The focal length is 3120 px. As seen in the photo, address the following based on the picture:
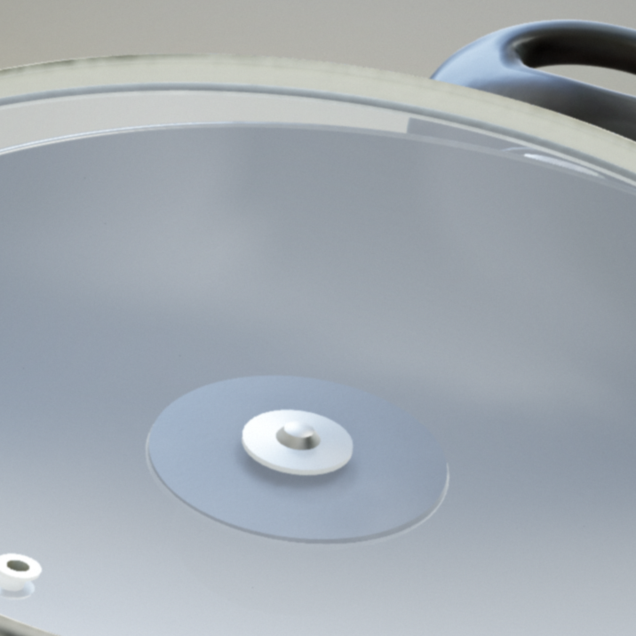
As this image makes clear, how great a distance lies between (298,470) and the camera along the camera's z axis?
0.61 metres

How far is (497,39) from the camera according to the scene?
75.4cm

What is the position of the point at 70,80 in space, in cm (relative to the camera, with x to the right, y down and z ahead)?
(-5.5, -5.3, 69.3)

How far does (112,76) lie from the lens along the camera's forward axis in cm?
69.8

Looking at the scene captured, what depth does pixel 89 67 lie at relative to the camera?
0.69 m

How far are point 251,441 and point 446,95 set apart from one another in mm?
126

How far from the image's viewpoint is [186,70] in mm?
703

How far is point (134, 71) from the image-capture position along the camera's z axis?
0.70 m

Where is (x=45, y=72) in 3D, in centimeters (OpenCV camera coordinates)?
(-6.0, -5.4, 68.9)

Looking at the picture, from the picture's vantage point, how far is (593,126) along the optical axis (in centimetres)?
69.3

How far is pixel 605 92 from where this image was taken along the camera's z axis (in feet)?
2.40

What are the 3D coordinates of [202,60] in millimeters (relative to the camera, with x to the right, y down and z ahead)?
(-26, -58, 702)

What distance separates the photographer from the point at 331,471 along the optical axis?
609 millimetres
